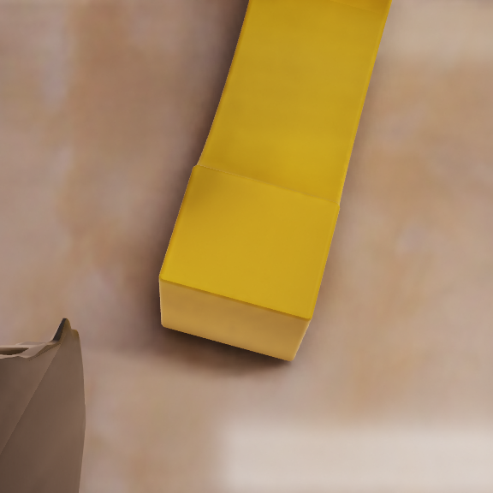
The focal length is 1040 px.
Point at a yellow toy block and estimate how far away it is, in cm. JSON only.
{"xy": [253, 221], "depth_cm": 15.4}
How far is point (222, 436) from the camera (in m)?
0.170
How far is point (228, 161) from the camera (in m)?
0.163
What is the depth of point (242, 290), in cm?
15.1
